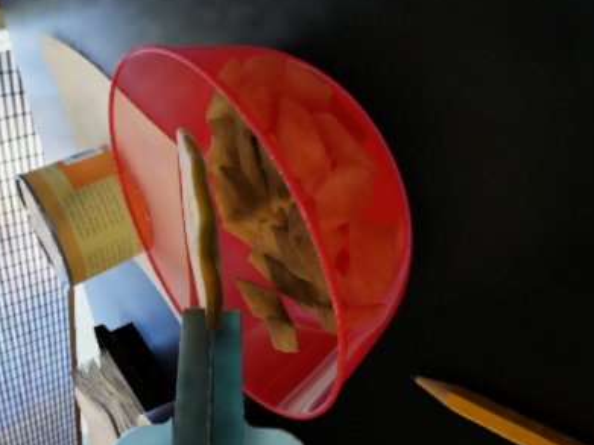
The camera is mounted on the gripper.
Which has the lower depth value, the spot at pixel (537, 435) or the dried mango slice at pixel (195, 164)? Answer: dried mango slice at pixel (195, 164)
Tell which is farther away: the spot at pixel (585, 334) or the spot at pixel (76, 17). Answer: spot at pixel (76, 17)
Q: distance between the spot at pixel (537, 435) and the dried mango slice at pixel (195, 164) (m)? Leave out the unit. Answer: 0.111
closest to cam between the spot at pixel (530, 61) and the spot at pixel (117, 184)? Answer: spot at pixel (530, 61)
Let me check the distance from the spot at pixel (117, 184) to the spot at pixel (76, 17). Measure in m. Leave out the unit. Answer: 0.105
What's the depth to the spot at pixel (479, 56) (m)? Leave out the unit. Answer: 0.111
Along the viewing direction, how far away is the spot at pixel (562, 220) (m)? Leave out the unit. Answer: 0.113
